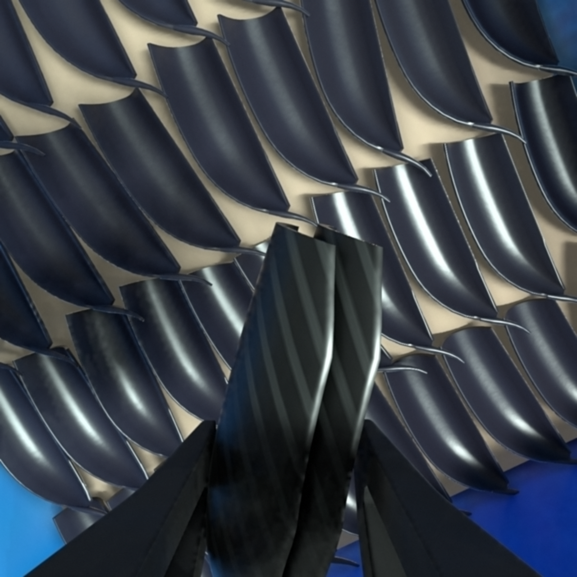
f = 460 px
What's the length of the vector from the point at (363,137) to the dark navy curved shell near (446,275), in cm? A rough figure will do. 9 centimetres
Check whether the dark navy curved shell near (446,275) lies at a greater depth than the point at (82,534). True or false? true
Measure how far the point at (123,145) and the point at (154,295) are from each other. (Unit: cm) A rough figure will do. 8 centimetres
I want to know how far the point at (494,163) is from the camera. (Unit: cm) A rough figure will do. 24 centimetres
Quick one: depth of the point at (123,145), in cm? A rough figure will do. 24 centimetres
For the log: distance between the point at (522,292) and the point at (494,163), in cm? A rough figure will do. 7 centimetres
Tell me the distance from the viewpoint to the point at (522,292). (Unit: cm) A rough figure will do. 26 centimetres
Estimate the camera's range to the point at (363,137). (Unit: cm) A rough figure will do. 23 centimetres
